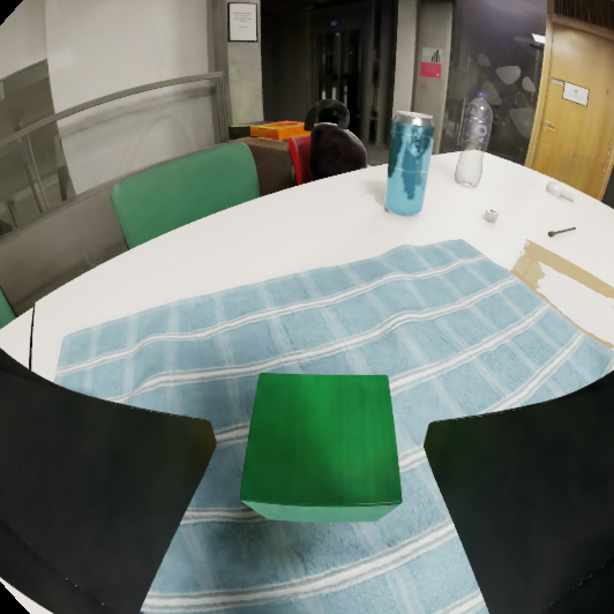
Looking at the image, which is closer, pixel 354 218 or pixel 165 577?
pixel 165 577

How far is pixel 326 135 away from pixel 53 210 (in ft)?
4.14

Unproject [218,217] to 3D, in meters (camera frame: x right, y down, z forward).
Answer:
(-0.149, -0.148, 0.468)

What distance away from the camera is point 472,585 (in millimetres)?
99

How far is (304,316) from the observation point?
278 mm

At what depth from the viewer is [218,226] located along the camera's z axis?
17.36 inches

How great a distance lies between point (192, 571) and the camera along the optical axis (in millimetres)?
115

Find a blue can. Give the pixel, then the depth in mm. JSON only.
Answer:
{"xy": [419, 145], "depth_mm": 361}

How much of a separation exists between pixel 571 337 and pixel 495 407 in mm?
151

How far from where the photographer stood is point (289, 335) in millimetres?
263

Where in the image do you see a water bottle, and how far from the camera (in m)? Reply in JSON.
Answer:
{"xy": [468, 179], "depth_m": 0.560}

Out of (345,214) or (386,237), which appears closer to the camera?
(386,237)

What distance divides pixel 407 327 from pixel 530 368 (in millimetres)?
126

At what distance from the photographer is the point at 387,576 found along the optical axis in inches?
4.28

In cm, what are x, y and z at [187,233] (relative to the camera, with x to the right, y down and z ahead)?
(-18.8, -11.3, 43.1)

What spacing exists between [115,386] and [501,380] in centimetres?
33.6

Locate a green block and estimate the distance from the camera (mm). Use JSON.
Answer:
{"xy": [317, 422], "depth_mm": 96}

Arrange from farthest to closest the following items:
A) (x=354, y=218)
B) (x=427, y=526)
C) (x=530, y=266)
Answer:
(x=354, y=218) → (x=530, y=266) → (x=427, y=526)

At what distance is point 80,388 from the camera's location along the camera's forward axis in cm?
21.7

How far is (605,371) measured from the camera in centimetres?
18.4
